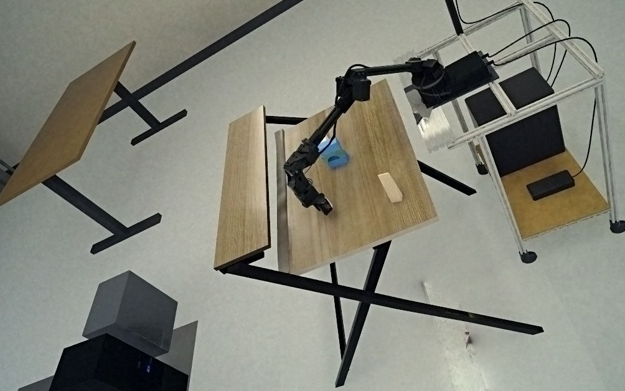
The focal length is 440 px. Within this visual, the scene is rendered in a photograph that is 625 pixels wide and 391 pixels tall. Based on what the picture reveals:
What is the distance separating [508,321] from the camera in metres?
1.412

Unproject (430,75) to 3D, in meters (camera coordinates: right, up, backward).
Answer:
(0.326, 0.332, -1.229)

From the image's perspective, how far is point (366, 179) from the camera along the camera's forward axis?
124.1cm

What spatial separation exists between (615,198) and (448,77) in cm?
66.9

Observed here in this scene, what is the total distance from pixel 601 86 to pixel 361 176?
63.6 centimetres

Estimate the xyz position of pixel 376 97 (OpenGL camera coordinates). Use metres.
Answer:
(0.211, 0.320, -1.459)

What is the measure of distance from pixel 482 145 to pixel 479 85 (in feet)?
0.583

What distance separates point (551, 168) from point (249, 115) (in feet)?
3.598

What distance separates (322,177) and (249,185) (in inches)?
8.76

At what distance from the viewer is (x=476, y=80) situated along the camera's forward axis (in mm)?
1238

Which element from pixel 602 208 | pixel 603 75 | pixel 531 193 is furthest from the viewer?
pixel 531 193

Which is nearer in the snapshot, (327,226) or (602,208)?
(327,226)

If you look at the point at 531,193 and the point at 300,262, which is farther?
the point at 531,193

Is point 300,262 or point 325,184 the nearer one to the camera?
point 300,262

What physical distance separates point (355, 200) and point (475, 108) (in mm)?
651

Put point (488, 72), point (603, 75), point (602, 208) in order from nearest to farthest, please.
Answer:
point (603, 75), point (488, 72), point (602, 208)

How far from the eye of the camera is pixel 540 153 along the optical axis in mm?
1616

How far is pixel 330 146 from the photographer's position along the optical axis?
1279 millimetres

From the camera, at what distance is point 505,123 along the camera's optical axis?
116.6 centimetres

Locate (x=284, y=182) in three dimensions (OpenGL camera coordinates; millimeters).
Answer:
(-88, 41, -1413)

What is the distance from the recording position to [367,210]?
1.168 meters

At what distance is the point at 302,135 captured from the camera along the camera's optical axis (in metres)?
1.543

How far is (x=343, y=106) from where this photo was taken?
111.9cm
